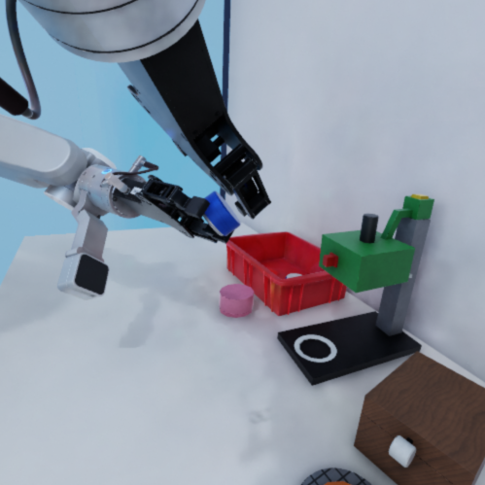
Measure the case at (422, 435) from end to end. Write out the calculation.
True size ≈ 12.7 cm
Edge pixels: (397, 483), (457, 373)
Size in the image = √((457 − 397)² + (483 − 373)²) = 125 px
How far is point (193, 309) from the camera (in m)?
0.541
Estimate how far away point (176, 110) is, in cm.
13.1
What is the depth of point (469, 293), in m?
0.439
